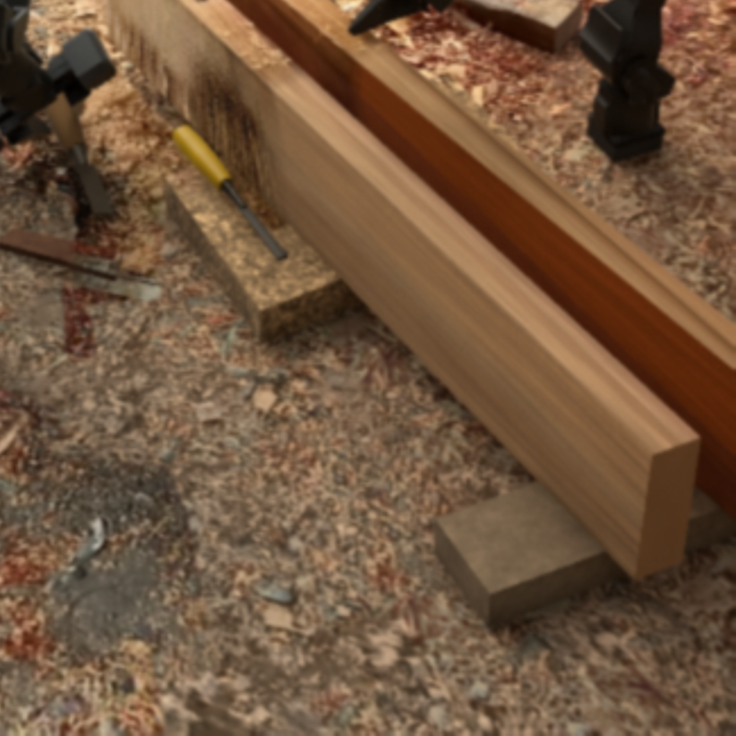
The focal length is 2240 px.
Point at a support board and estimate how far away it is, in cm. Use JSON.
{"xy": [499, 560], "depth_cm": 198.0}
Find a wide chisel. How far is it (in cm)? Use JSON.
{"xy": [62, 121], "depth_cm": 252.8}
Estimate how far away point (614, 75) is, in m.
2.382
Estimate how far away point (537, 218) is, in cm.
210.7
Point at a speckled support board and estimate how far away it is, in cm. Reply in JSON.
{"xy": [223, 229], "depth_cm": 235.0}
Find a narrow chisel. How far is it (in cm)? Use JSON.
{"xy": [202, 155], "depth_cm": 241.0}
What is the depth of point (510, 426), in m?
2.062
